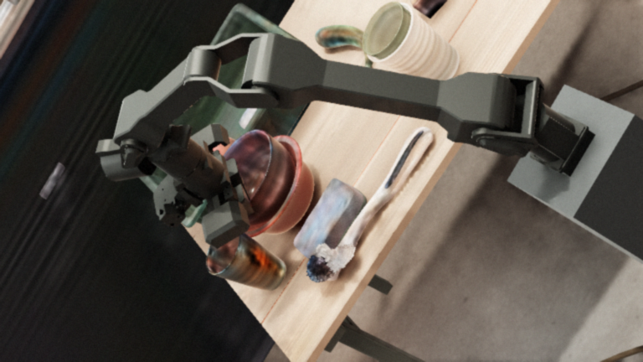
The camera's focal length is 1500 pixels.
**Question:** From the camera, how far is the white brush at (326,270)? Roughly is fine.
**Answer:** Approximately 2.0 m.

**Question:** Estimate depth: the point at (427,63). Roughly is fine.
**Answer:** It's about 2.0 m away.

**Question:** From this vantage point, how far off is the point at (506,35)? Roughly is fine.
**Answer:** The camera is 2.0 m from the point at (506,35).

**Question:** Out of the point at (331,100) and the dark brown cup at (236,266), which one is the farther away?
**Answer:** The dark brown cup at (236,266), it's more distant.

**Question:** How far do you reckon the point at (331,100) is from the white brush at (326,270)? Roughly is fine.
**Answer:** About 0.3 m.

